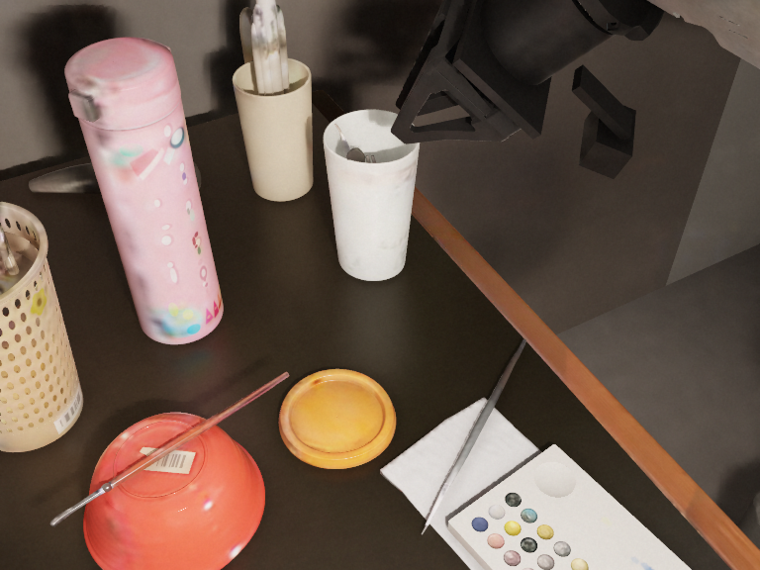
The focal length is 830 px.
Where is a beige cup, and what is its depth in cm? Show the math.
Position in the image: (286, 113)
Endpoints: (236, 101), (311, 100)
Apparent span = √((311 − 236)² + (101 − 100)²) = 75 px
Actual span ≈ 6.3 cm
Depth = focal length × actual span / apparent span = 830 × 6.3 / 75 = 69.7 cm
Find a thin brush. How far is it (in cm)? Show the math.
Position in the image: (71, 510)
Endpoints: (50, 523), (288, 373)
Apparent span = √((288 − 50)² + (523 − 373)²) = 281 px
Actual span ≈ 16.3 cm
Depth = focal length × actual span / apparent span = 830 × 16.3 / 281 = 48.1 cm
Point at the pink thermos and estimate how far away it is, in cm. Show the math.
Position in the image: (171, 226)
Endpoints: (113, 234), (203, 216)
Apparent span = √((203 − 113)² + (234 − 216)²) = 92 px
Actual span ≈ 6.1 cm
Depth = focal length × actual span / apparent span = 830 × 6.1 / 92 = 55.0 cm
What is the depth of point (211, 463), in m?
0.492
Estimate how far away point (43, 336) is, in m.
0.511
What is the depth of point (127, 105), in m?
0.482
